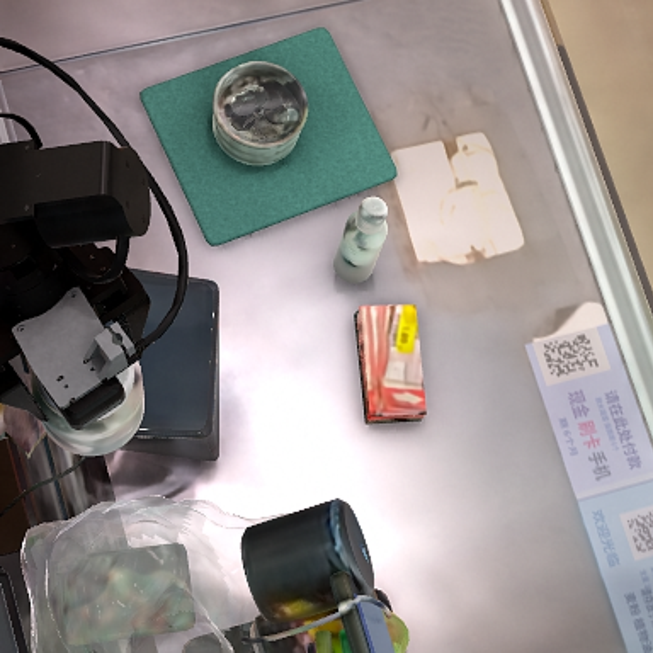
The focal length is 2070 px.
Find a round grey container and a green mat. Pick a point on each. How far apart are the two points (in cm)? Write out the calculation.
Round grey container: pixel (252, 90), depth ≈ 180.7 cm
Green mat: pixel (228, 196), depth ≈ 180.5 cm
Offset across the image ≈ 9.4 cm
Depth offset = 180.7 − 180.5 = 0.2 cm
Distance = √(offset across the image² + depth offset²) = √(9.4² + 0.2²) = 9.4 cm
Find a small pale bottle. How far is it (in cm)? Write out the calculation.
Location: (364, 247)
Edges: (340, 242), (378, 255)
Size in the image = √((378 − 340)² + (255 − 242)²) = 40 px
True size ≈ 3.5 cm
Depth = focal length × true size / size in the image = 2070 × 3.5 / 40 = 181.1 cm
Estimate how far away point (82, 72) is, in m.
1.827
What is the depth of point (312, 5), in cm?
188.8
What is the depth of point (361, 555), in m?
1.459
